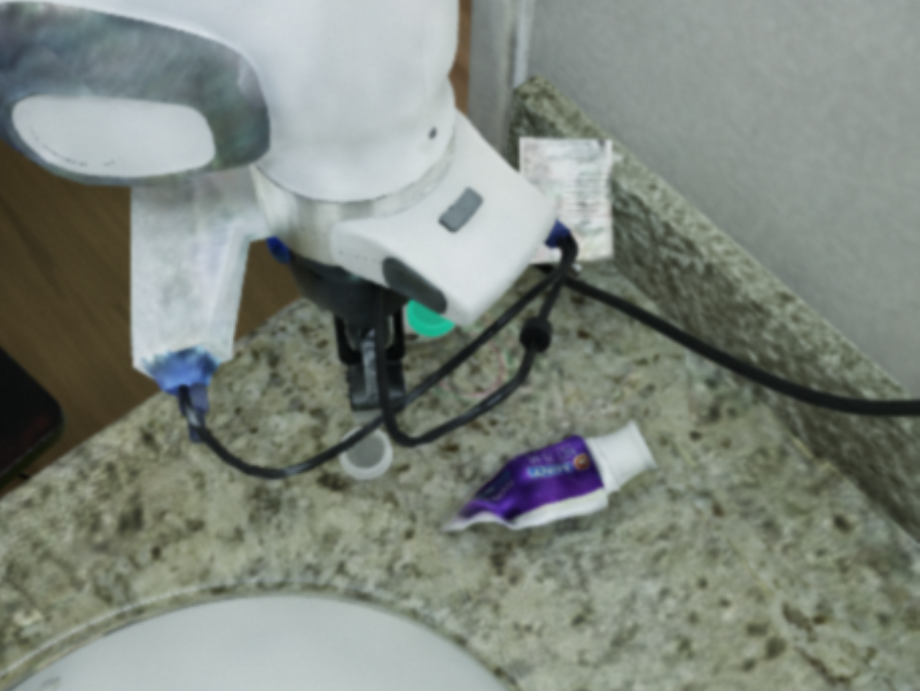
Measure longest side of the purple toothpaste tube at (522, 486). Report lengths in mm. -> 95
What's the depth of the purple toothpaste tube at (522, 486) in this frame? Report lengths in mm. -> 611
